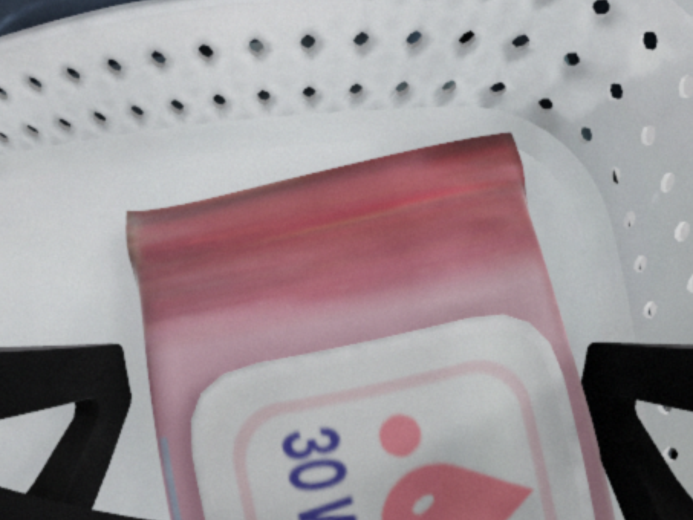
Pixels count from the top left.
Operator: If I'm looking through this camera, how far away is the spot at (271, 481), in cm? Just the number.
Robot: 7.9
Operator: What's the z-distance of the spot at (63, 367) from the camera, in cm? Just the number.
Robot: 7.4
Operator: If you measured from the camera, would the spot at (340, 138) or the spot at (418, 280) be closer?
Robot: spot at (418, 280)
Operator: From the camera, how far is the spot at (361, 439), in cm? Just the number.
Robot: 8.1
